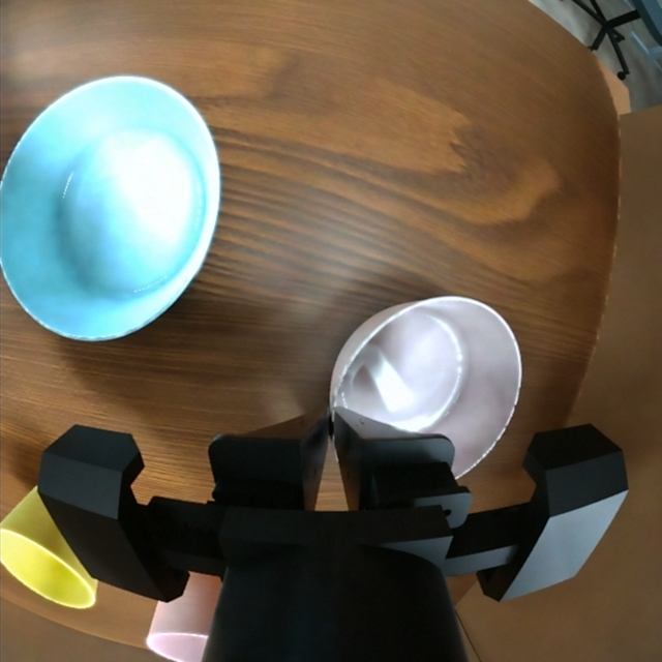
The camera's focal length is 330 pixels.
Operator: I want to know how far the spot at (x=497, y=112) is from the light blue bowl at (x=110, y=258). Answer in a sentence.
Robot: They're about 26.9 centimeters apart.
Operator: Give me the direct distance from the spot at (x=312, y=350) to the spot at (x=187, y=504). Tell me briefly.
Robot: Around 12.5 centimeters.
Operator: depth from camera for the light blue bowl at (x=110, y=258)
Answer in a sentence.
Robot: It's roughly 14.9 centimeters from the lens.
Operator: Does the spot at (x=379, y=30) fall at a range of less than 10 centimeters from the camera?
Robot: No
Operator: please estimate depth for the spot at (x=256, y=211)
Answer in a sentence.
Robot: I'd say 16.5 centimeters.
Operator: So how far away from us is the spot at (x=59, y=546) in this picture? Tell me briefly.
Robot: Estimated at 10.7 centimeters.
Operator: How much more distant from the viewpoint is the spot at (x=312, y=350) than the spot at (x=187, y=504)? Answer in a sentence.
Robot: The spot at (x=312, y=350) is farther by 11.6 centimeters.
